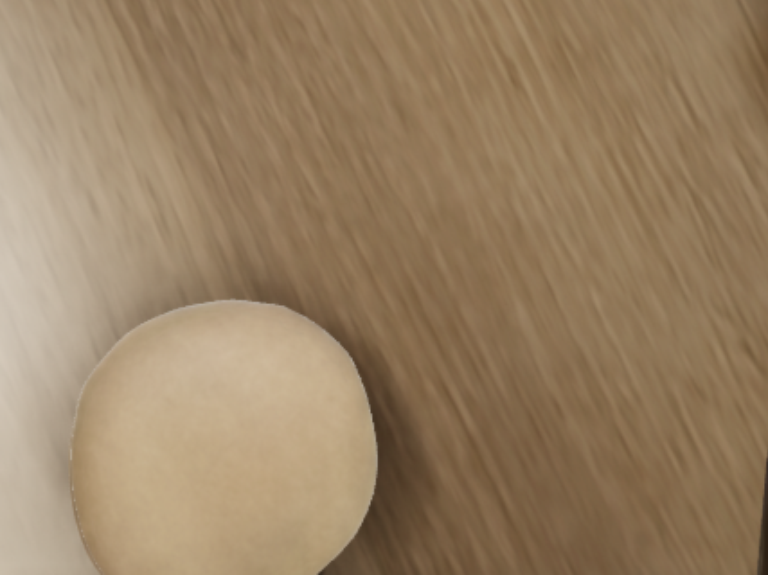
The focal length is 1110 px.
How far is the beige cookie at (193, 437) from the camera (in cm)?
18.6
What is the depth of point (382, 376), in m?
0.21
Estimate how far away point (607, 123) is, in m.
0.22
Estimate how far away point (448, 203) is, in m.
0.22
